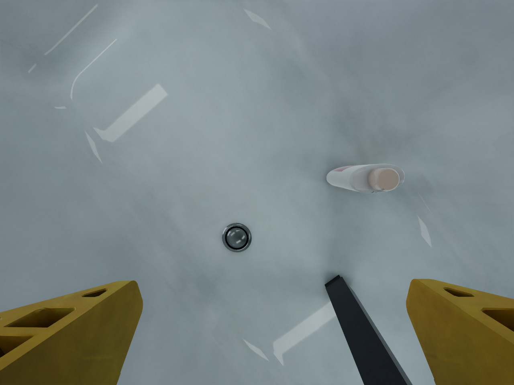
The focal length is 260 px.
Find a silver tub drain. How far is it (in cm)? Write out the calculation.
Position in the image: (233, 236)
Edge pixels: (227, 233), (245, 242)
Apparent size = √((245 − 227)² + (242 − 233)²) = 20 px
Physical size ≈ 4.4 cm
Distance from the camera = focal length × physical size / apparent size = 260 × 4.4 / 20 = 57.2 cm
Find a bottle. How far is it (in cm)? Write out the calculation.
Position in the image: (359, 177)
Edge pixels: (364, 164), (366, 193)
Apparent size = √((366 − 364)² + (193 − 164)²) = 29 px
Physical size ≈ 4.1 cm
Distance from the camera = focal length × physical size / apparent size = 260 × 4.1 / 29 = 36.8 cm
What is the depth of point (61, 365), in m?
0.063
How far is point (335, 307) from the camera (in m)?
0.466
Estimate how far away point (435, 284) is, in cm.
8.0
